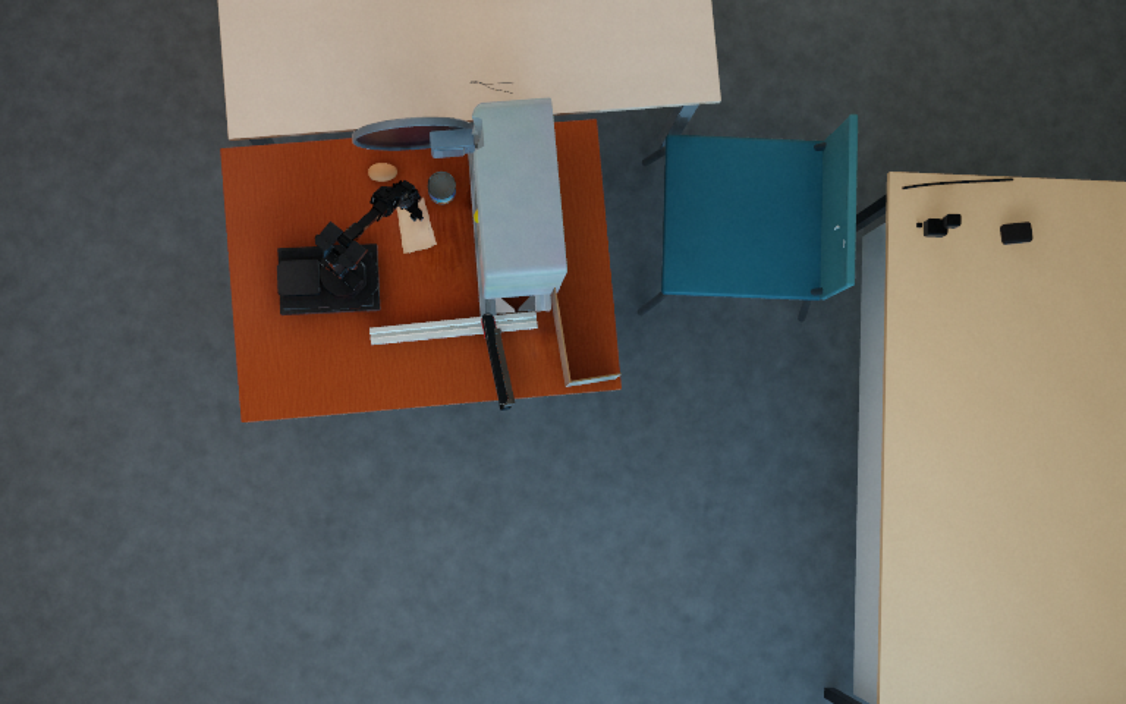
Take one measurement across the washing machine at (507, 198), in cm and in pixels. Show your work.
Actual size ≈ 18.3 cm
Edges: (475, 201), (559, 194)
Size in pixels = √((559 - 475)² + (201 - 194)²) = 84 px
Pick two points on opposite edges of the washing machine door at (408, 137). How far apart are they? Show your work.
Actual size ≈ 27.7 cm
Edges: (351, 137), (474, 137)
Size in pixels = 474 - 351 = 123 px
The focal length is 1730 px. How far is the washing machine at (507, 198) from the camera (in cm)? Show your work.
Depth = focal length · actual size / size in pixels = 1730 · 18.3 / 84 = 376.9 cm
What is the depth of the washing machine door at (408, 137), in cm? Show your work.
Depth = focal length · actual size / size in pixels = 1730 · 27.7 / 123 = 389.6 cm
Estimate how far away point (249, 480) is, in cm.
482.4
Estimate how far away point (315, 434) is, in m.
4.843
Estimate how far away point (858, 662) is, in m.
4.630
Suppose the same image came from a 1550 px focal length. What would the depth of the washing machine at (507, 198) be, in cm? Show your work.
Depth = focal length · actual size / size in pixels = 1550 · 18.3 / 84 = 337.7 cm
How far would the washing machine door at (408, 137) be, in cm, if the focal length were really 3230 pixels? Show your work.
Depth = focal length · actual size / size in pixels = 3230 · 27.7 / 123 = 727.4 cm
